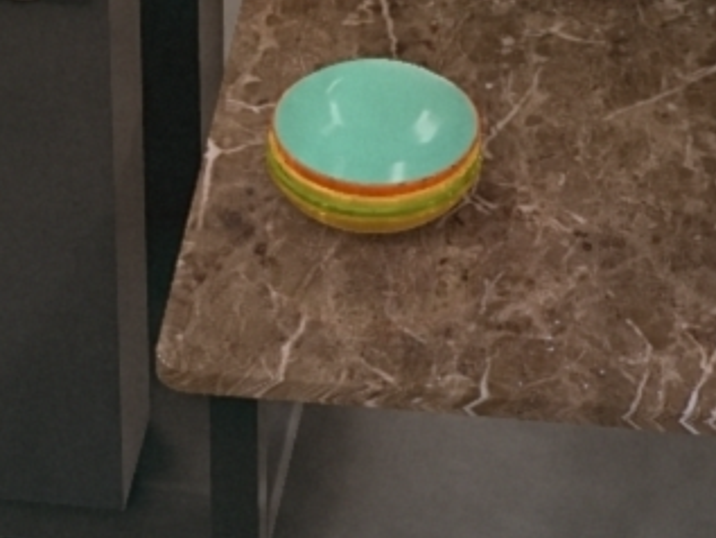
[request] Which one's nearer, the yellow band seen at <452, 179> or point <489, 496>?
[reply] the yellow band seen at <452, 179>
[request] At what distance from the camera does the orange band seen at <308, 172> appear (m)?
[reply] 4.48 m
[request] How far off is the orange band seen at <308, 172> from point <489, 496> (m)?
[reply] 1.00 m
[request] Give an estimate of the distance between point <256, 57> and the yellow band seen at <452, 179>. (Unit: m)
[reply] 0.31 m
[request] Would you say point <653, 306> is behind point <71, 453>, depth-wise, from the camera's view? Yes or no?
[reply] no
[request] Judge whether point <256, 57> lies more than 9.4 m away from the camera. Yes or no?
[reply] no
[request] Report the depth value at point <674, 229>. (Unit: m)
[reply] 4.55 m
